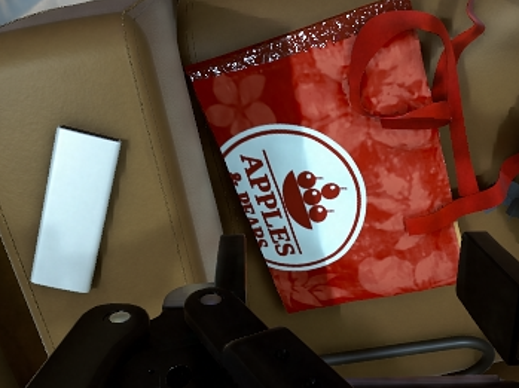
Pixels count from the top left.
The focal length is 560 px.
### What would you say the width of the white rectangular block is? Use cm.
approx. 3.3 centimetres

### Distance of the white rectangular block from the lens? Use cm.
approx. 30.9 centimetres

### depth from camera for the red bag
Use cm.
approx. 52.4 centimetres

